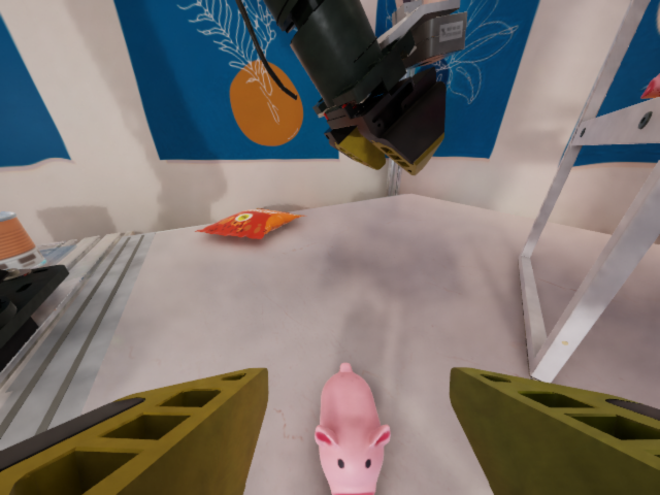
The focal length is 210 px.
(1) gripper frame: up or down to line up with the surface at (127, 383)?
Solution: down
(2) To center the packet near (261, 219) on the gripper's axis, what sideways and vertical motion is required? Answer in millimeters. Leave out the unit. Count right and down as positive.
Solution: -131, -67
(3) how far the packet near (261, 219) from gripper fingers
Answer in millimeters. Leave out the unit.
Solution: 340
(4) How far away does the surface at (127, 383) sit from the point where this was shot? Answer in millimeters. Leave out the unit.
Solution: 141
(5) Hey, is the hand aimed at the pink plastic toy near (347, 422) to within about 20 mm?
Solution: no
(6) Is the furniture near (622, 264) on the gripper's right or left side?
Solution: right
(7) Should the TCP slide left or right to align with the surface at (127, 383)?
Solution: left
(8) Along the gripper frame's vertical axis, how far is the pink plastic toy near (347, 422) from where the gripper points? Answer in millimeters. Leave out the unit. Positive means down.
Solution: 34
